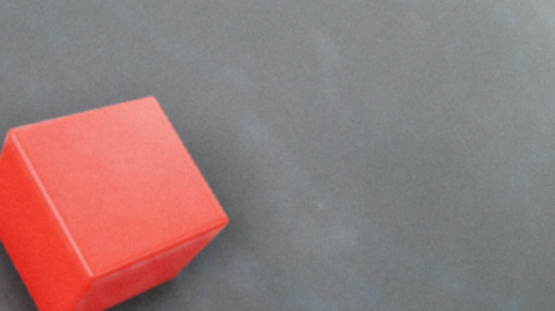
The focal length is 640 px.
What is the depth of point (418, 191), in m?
0.203
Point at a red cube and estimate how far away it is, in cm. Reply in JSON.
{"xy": [90, 232], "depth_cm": 10.6}
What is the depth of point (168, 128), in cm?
12.4
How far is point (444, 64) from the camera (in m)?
0.245
